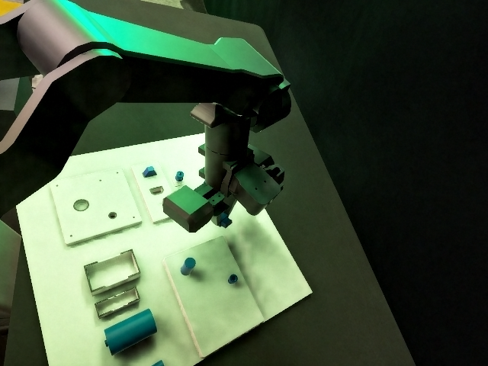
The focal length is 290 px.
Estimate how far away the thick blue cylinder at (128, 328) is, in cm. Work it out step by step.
Actual size ~ 3.2 cm
Endpoints: (124, 320), (135, 342)
Size in the image = sqrt((135 - 124)**2 + (342 - 320)**2) = 25 px
Distance from the camera = focal length * actual size / size in the image = 290 * 3.2 / 25 = 37.1 cm
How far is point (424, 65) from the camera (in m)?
0.828
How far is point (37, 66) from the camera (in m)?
0.144
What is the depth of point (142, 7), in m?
0.817
